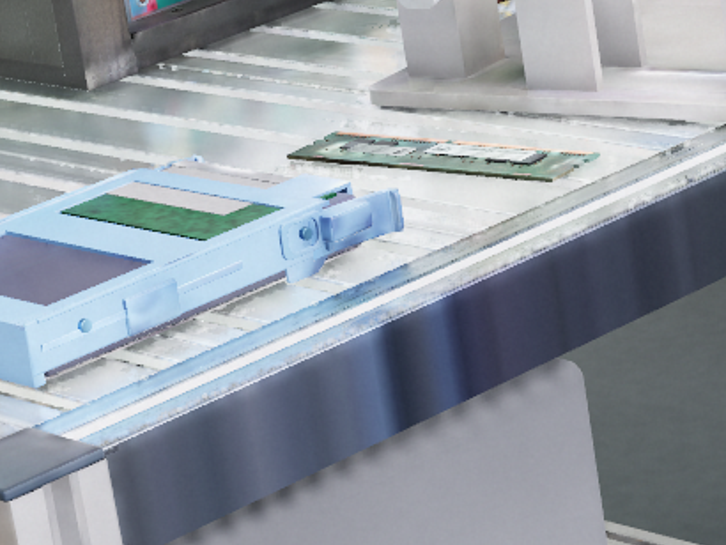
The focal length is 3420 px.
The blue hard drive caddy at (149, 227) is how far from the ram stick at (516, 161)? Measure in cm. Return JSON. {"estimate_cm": 16}
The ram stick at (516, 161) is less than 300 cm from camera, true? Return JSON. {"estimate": true}
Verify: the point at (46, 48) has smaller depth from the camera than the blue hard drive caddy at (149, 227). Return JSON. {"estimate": false}
